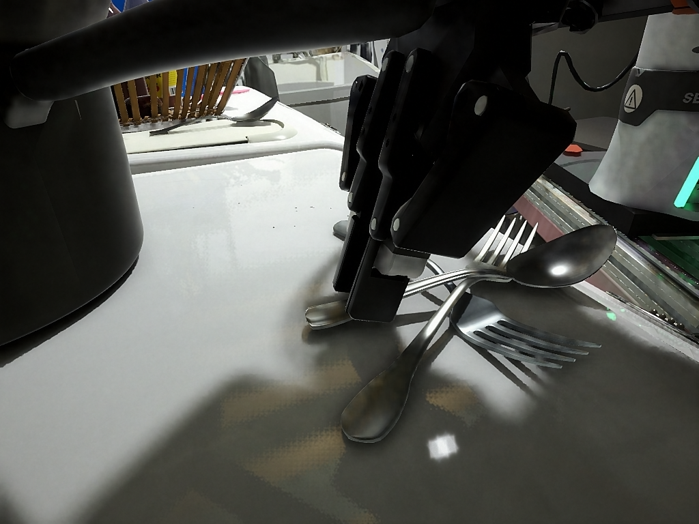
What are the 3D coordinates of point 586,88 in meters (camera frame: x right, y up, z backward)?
(0.352, 0.258, -0.609)

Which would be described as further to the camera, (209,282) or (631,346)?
(209,282)

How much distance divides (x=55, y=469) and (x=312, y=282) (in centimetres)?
13.0

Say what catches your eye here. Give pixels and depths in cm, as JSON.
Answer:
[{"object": "wooden basket", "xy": [232, 81], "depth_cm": 60.6}, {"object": "spoon", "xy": [565, 250], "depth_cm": 22.4}, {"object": "fork", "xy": [483, 316], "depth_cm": 18.8}]

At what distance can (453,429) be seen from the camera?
14.0cm

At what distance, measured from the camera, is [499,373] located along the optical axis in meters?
0.161

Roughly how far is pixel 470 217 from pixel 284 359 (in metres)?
0.095

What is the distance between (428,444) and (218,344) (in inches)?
3.87

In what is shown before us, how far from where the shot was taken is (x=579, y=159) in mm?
647

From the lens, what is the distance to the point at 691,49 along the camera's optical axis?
1.319 ft

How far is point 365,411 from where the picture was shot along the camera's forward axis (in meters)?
0.143

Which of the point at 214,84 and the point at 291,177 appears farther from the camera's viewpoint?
the point at 214,84

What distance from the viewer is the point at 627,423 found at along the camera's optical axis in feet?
0.459

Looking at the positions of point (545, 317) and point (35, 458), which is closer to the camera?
point (35, 458)

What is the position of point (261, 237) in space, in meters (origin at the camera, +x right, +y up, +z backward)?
(-0.059, 0.017, -0.274)

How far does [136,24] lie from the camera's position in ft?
0.349

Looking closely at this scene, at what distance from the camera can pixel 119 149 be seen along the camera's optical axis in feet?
0.721

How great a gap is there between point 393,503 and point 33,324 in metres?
0.171
